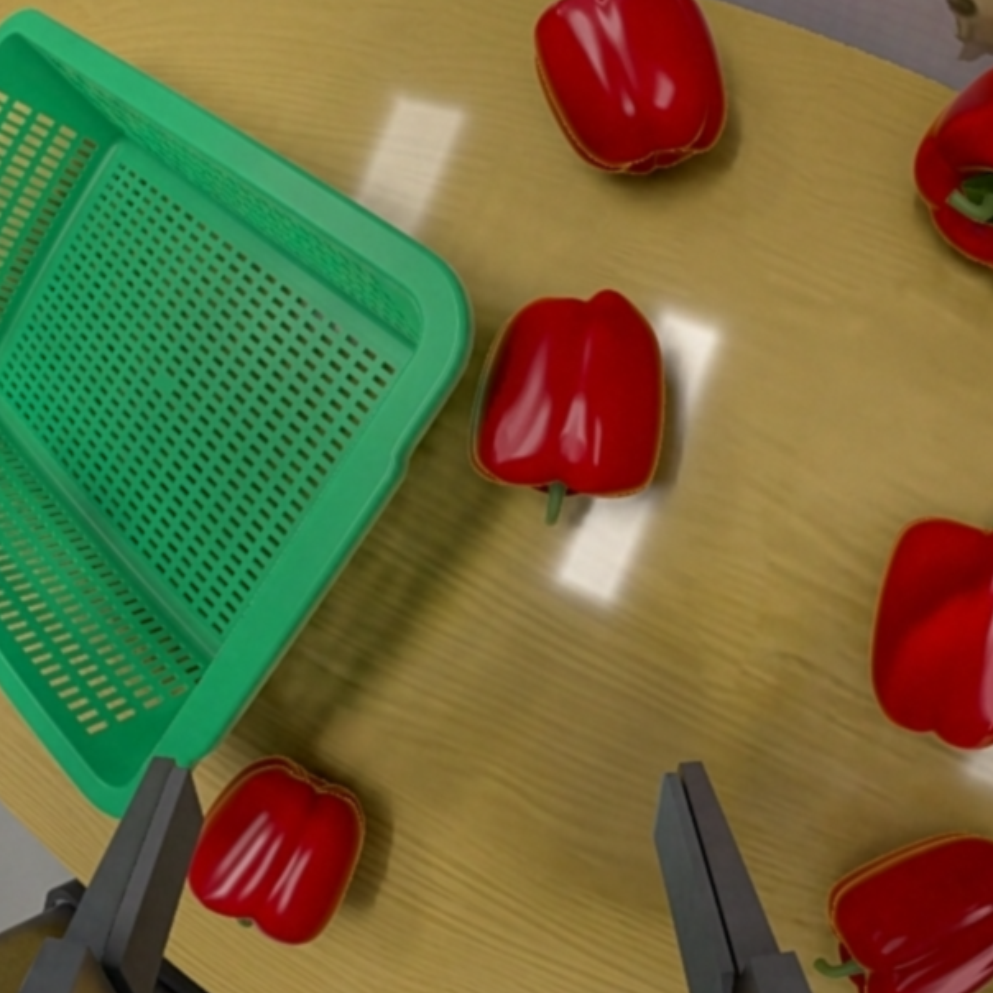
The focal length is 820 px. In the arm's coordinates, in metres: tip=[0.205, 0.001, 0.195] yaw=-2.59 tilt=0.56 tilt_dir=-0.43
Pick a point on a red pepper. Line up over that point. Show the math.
Red pepper: at (587, 429)
Spot straight below the gripper: (615, 623)
Error right in the picture ~ 0.001 m
Error up in the picture ~ 0.076 m
Picture right, in the arm's axes = (cos(yaw), sin(yaw)) = (cos(-2.59), sin(-2.59)) = (-0.852, -0.524)
Picture up, in the arm's axes = (-sin(yaw), cos(yaw)) = (0.524, -0.852)
Move = error right * picture right + error up * picture up = 0.001 * (-0.852, -0.524) + 0.076 * (0.524, -0.852) = (0.039, -0.065) m
Target = tip + move = (0.205, 0.001) + (0.039, -0.065) = (0.244, -0.064) m
Length of the move = sqrt(0.039**2 + (-0.065)**2) = 0.076 m
Lined up to begin with (within 0.02 m)? 0.076 >= 0.02, so no
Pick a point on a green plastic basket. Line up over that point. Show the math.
Green plastic basket: at (232, 170)
Spot straight below the gripper: (615, 623)
Error right in the picture ~ -0.122 m
Error up in the picture ~ 0.174 m
Picture right, in the arm's axes = (cos(yaw), sin(yaw)) = (cos(-2.59), sin(-2.59)) = (-0.852, -0.524)
Picture up, in the arm's axes = (-sin(yaw), cos(yaw)) = (0.524, -0.852)
Move = error right * picture right + error up * picture up = -0.122 * (-0.852, -0.524) + 0.174 * (0.524, -0.852) = (0.195, -0.084) m
Target = tip + move = (0.205, 0.001) + (0.195, -0.084) = (0.400, -0.083) m
Length of the move = sqrt(0.195**2 + (-0.084)**2) = 0.212 m
Lined up to begin with (within 0.02 m)? 0.212 >= 0.02, so no
